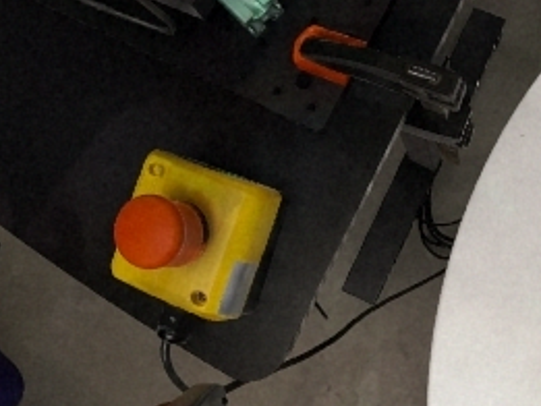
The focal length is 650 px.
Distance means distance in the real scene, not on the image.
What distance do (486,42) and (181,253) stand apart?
0.999 metres

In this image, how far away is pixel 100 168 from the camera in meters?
0.443

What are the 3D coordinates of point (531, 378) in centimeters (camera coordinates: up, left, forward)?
(-14.3, -20.4, 47.6)

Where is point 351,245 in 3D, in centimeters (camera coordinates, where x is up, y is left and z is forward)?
(-8.2, -15.4, 123.9)

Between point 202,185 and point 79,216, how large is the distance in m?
0.133

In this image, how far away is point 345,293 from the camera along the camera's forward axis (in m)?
1.230

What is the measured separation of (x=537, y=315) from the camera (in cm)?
48.1

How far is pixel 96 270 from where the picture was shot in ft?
1.424

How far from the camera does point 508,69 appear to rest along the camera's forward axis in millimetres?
1198

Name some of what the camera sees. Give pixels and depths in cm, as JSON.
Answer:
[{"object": "emergency stop button", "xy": [146, 224], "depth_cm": 31.1}]

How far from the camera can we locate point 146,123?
437 mm

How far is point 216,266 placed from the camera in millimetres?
349

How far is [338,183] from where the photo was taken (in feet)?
1.288
